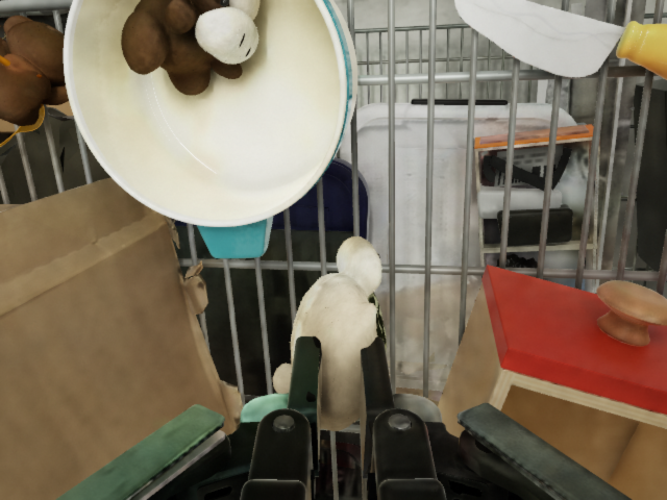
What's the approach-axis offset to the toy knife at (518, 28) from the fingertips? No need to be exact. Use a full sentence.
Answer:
Counting only the direction the gripper points, the toy knife at (518, 28) is ahead of the jaw tips by 12 cm.
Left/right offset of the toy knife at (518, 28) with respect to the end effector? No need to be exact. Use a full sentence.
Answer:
The lateral move that lines the hand up with the toy knife at (518, 28) is 8 cm right.
